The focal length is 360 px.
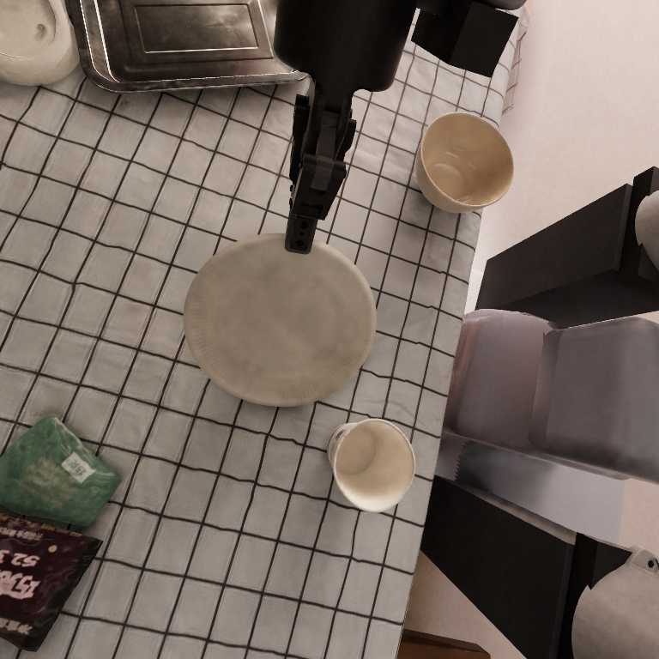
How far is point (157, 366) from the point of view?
1.178ft

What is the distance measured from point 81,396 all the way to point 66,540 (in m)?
0.12

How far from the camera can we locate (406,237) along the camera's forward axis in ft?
1.43

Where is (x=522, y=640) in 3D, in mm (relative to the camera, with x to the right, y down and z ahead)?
(232, 373, 428)

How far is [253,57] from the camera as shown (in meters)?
0.43

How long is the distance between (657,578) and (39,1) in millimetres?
888

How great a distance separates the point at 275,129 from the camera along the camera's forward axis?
0.42m

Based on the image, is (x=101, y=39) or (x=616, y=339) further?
(x=616, y=339)

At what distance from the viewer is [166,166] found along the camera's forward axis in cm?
39.3

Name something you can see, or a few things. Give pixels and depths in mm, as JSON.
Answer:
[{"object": "beige bowl", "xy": [458, 158], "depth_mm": 453}, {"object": "green snack packet", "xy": [39, 468], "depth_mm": 308}, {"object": "white paper cup", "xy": [359, 448], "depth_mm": 381}, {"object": "white plate", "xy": [306, 350], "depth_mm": 359}]

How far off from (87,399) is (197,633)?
242 millimetres

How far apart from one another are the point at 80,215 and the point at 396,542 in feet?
1.55

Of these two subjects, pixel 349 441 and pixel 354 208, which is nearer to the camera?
pixel 349 441

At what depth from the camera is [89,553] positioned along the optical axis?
1.015 feet

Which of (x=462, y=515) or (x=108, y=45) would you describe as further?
(x=462, y=515)

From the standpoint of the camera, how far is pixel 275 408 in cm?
37.5

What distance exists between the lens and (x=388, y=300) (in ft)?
1.37

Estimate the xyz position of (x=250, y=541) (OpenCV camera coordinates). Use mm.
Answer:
(-77, 208, 352)
